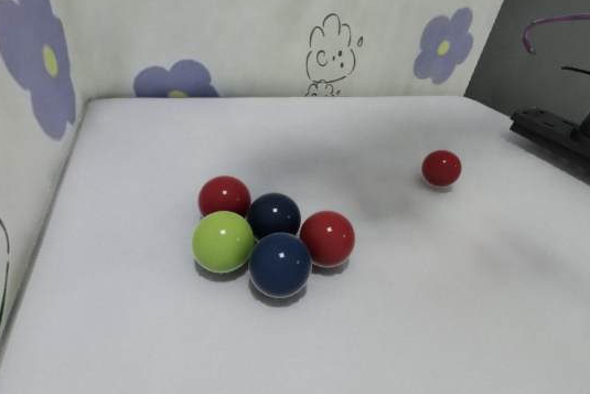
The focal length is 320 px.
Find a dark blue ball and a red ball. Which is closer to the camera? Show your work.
Dark blue ball: pixel (275, 266), depth ≈ 16.3 cm
Red ball: pixel (444, 167), depth ≈ 28.4 cm
Comparison: 16.3 < 28.4
Closer: dark blue ball
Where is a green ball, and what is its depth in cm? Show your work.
Pixel: (217, 238)
Edge pixels: (199, 264), (244, 219)
Size in the image = √((244 - 199)² + (264 - 219)²) = 64 px
Physical size ≈ 3.5 cm
Depth = focal length × physical size / size in the image = 320 × 3.5 / 64 = 17.5 cm
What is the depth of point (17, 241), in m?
0.178
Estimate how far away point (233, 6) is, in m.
0.388
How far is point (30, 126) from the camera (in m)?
0.220
